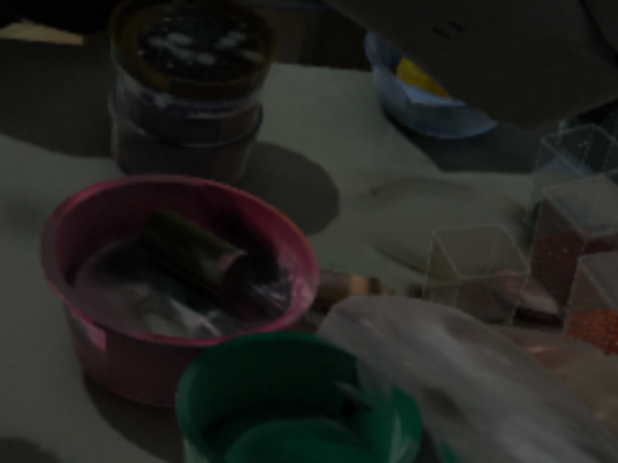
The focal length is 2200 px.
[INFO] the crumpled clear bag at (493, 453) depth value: 116 cm.
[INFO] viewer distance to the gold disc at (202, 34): 140 cm.
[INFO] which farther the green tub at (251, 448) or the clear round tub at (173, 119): The clear round tub.
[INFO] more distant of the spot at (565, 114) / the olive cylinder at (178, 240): The olive cylinder at (178, 240).
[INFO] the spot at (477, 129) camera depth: 150 cm.
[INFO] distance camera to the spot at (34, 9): 149 cm.
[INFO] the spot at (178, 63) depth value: 137 cm.
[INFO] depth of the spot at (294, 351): 119 cm.
